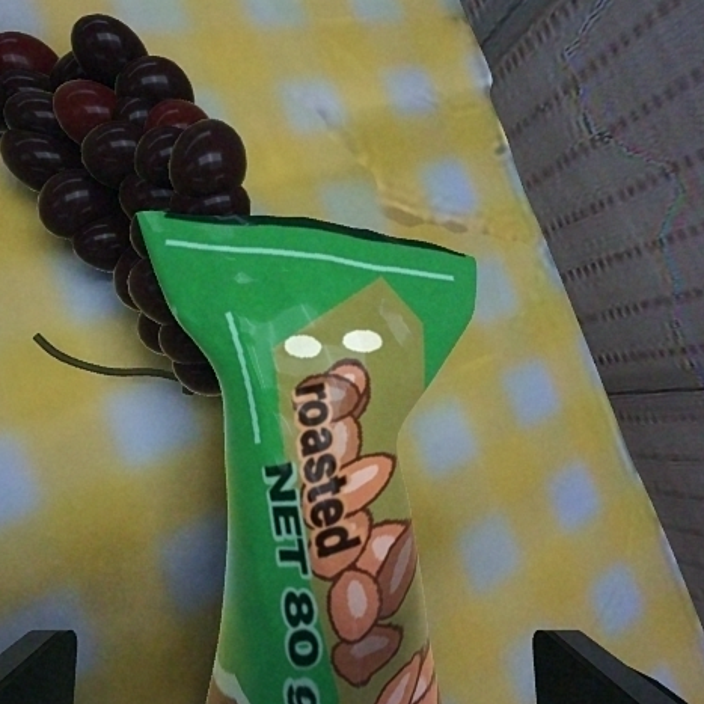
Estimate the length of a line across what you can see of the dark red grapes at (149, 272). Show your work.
True span ~ 11.7 cm
Edge pixels: (70, 51), (192, 392)
Span in the image = sqrt((192 - 70)**2 + (392 - 51)**2) = 362 px
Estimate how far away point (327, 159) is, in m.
0.184
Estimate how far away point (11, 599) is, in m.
0.128
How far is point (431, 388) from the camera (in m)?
0.185
